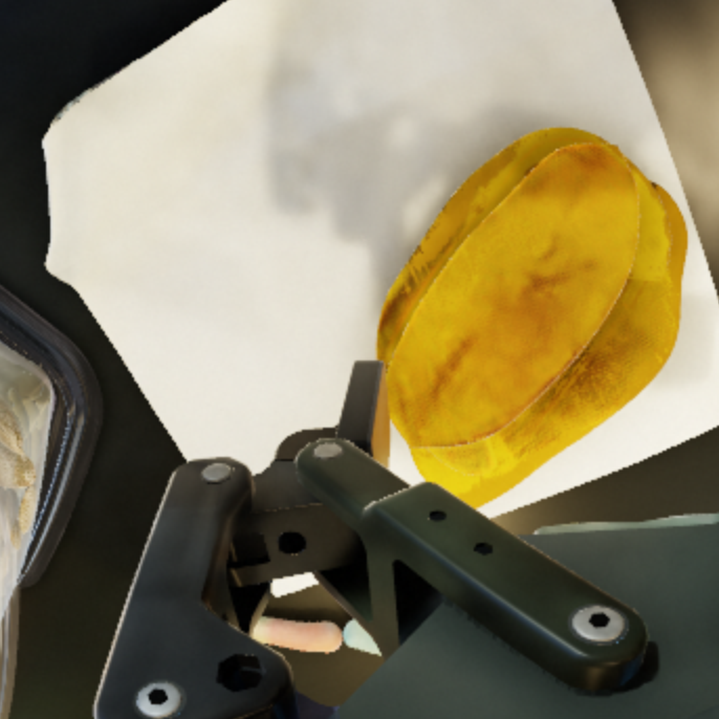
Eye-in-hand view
Measured from the camera, pixel column 1, row 158 is 176 millimetres away.
In this image, the depth of pixel column 149, row 193 is roughly 170 millimetres.
From where the picture was taken, pixel column 313, row 290 is about 180 millimetres away.
Between pixel column 281, row 686 and pixel column 462, row 357, the object deeper in the scene is pixel column 462, row 357.
